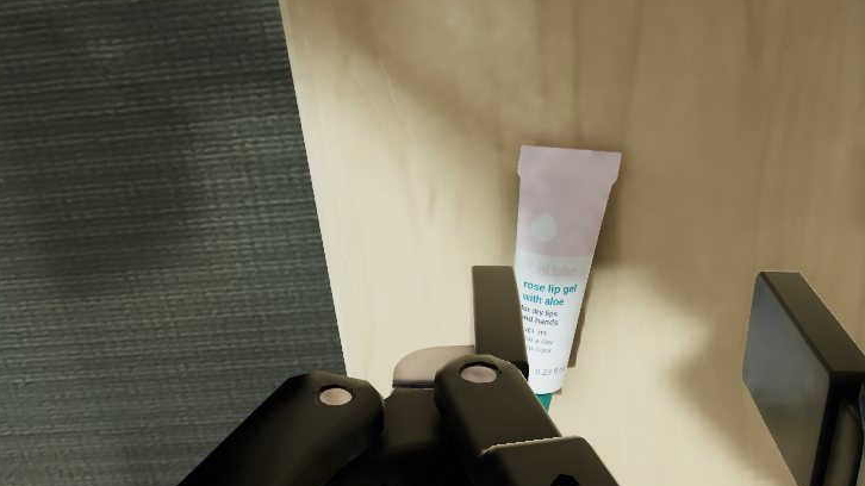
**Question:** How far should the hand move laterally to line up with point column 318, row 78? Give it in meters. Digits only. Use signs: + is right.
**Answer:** -0.063

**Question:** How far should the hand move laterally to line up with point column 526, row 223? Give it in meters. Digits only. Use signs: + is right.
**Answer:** -0.014

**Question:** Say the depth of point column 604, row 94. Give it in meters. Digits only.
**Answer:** 0.219

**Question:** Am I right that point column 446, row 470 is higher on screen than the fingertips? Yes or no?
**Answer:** no

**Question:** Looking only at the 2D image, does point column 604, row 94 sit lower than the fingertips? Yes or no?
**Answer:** no

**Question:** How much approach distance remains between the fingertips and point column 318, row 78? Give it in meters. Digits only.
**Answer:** 0.063

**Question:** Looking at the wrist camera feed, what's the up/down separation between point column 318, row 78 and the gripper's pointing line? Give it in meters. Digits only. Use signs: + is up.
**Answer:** 0.029

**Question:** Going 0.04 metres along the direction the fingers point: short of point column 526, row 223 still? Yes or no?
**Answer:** yes

